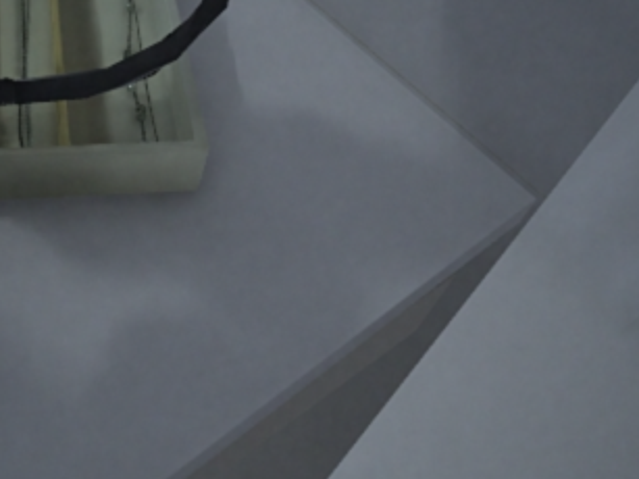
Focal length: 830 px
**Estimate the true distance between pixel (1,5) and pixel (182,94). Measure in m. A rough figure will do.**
0.10 m

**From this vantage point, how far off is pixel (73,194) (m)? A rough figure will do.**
0.30 m

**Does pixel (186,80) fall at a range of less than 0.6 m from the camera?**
yes

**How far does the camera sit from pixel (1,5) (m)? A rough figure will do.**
0.34 m

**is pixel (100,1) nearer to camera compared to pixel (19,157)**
no

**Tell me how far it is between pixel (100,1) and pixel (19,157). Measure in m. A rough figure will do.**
0.12 m

